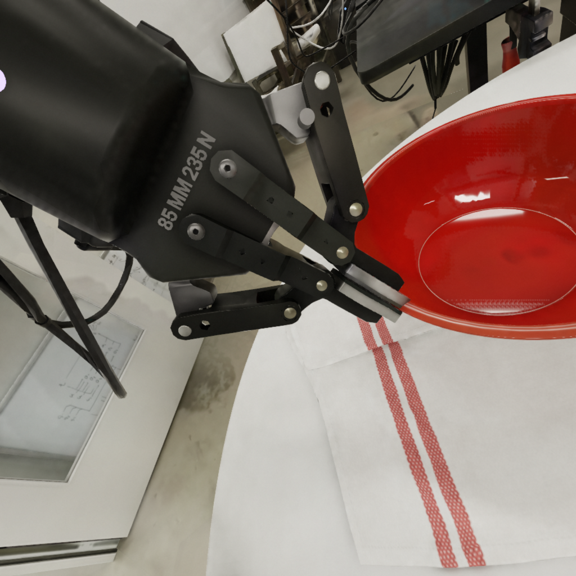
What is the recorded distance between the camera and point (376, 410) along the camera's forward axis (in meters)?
0.226

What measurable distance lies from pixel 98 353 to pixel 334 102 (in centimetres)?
15.5

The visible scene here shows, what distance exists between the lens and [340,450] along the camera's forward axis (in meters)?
0.223

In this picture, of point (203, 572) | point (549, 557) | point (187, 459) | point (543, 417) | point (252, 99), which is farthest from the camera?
point (187, 459)

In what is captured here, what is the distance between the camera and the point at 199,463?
3.737ft

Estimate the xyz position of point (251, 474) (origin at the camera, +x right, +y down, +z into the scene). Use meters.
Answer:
(-0.032, 0.165, 0.253)

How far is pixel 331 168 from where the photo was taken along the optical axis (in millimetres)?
112

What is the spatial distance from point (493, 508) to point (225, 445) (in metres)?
0.217

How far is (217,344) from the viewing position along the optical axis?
146.4 centimetres

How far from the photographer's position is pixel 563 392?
177mm

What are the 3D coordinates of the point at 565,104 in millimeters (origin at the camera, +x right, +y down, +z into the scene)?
(157, -104, 161)

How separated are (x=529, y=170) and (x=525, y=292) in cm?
8.6

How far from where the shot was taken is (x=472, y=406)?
7.74 inches

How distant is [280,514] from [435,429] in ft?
0.448

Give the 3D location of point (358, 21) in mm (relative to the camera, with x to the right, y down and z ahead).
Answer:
(141, -531, 567)

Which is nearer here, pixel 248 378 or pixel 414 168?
pixel 414 168

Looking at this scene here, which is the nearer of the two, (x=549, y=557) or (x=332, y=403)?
(x=549, y=557)

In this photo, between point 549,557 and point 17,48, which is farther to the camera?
point 549,557

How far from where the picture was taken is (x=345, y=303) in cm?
13.7

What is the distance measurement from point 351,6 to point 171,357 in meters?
1.380

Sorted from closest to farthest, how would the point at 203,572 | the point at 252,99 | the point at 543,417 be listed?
the point at 252,99
the point at 543,417
the point at 203,572

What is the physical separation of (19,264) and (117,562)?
116.2 cm

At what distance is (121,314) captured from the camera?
1.186 metres
